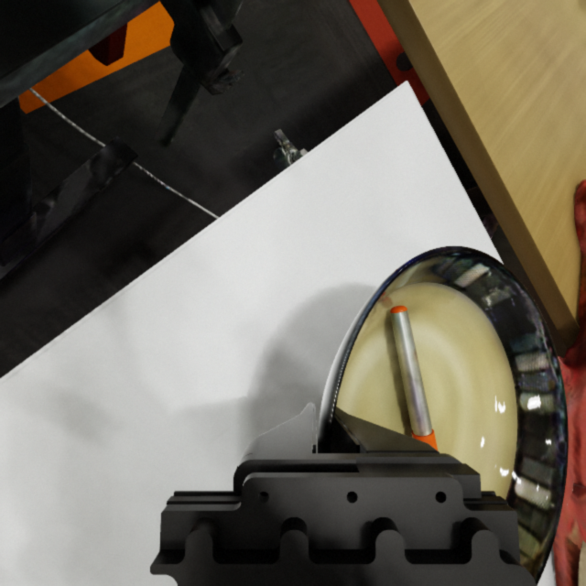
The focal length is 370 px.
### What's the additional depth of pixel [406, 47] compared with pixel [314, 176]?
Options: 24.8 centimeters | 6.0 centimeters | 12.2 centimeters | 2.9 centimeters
12.2 centimeters

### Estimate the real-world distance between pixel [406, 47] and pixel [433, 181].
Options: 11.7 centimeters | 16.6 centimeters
16.6 centimeters

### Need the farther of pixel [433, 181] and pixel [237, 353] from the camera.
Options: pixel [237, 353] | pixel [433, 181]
pixel [433, 181]

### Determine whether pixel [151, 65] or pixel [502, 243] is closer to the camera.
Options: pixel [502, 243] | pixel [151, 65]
pixel [151, 65]

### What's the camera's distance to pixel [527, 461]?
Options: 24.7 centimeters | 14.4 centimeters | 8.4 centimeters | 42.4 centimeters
24.7 centimeters

